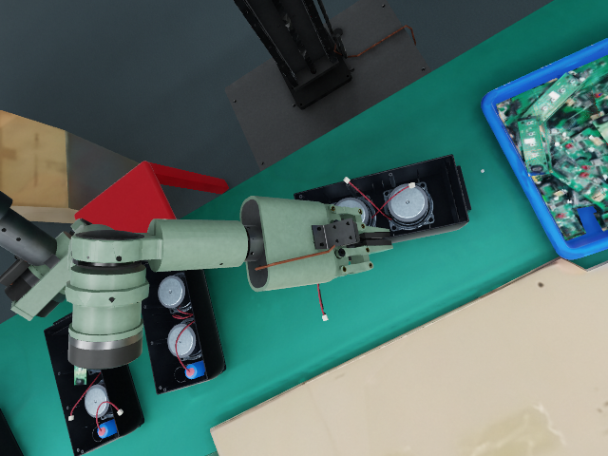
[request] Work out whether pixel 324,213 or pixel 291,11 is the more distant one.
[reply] Pixel 291,11.
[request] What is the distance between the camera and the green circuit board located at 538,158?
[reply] 52.8 centimeters.
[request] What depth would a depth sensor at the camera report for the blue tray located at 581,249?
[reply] 49.7 centimeters.
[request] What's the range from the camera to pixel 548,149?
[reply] 53.9 centimeters.
